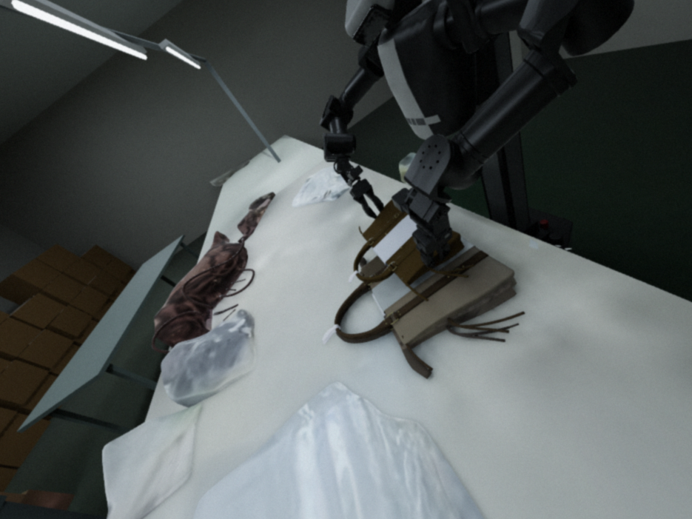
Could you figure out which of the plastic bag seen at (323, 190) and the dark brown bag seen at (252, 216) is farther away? the dark brown bag
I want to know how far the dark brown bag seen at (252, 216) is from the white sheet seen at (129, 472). 1790 millimetres
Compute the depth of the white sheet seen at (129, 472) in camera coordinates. 932 millimetres
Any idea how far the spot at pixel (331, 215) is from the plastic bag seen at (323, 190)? 431 millimetres
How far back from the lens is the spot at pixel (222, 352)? 1054 millimetres
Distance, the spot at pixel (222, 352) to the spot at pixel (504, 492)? 1002 millimetres
